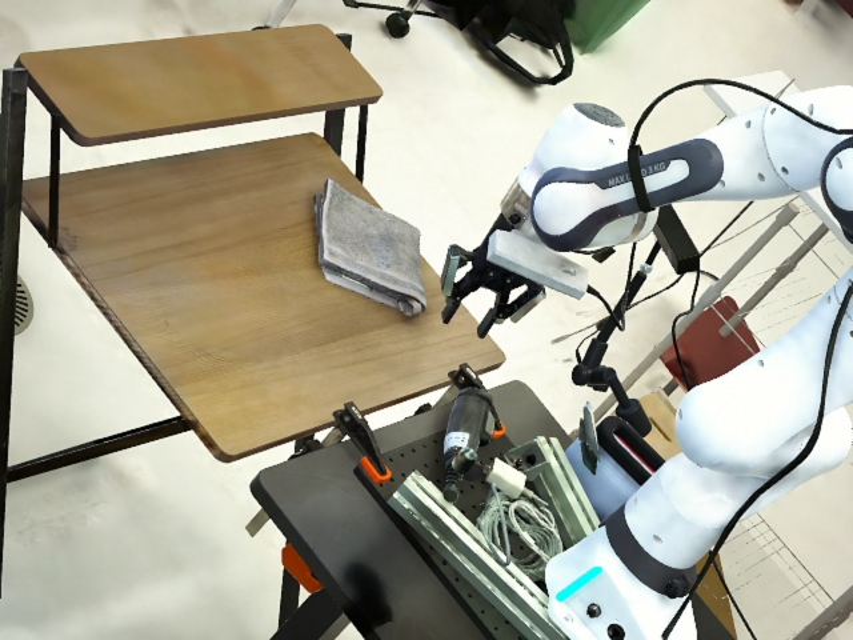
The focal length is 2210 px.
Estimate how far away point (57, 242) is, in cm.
270.3
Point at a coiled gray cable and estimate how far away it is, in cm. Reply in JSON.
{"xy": [548, 536], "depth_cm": 282.8}
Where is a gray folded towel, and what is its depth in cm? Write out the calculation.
Pixel: (377, 254)
Opposite edges: (315, 222), (423, 282)
Apparent size = √((423 − 315)² + (282 − 222)²) = 124 px
Real size ≈ 17.1 cm
Depth = focal length × real size ÷ apparent size = 2210 × 17.1 ÷ 124 = 304.8 cm
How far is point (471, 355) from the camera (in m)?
3.068
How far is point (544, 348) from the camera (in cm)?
461.6
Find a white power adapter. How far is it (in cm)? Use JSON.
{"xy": [503, 482], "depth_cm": 283.9}
